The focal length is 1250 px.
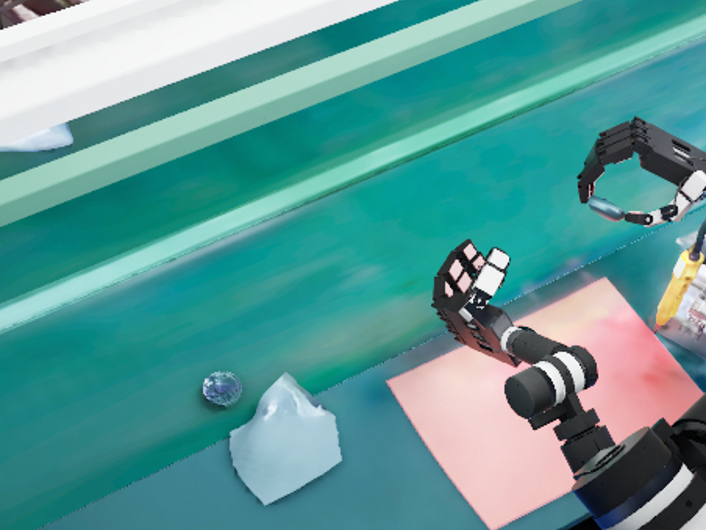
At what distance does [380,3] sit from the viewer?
1.457 meters

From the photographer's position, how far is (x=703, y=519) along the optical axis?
142.7cm

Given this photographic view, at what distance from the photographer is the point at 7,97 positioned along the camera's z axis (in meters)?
1.288

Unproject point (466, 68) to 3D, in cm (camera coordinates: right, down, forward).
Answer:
(25.2, -43.4, 280.1)

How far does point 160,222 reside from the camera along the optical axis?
8.139 ft

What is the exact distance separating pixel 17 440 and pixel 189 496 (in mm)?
321

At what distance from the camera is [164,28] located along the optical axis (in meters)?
1.363

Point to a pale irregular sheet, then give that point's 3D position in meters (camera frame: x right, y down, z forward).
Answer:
(281, 455), at (-0.123, 0.329, 2.135)

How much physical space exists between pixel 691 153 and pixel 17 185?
1.379 m

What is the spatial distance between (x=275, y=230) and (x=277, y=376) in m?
0.342

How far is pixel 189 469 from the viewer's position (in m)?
2.149

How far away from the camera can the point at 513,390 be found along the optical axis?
184.2cm

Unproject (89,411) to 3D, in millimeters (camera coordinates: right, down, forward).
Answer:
(-467, 261, 2208)

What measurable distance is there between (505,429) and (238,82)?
999mm

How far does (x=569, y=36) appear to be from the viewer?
2.883m
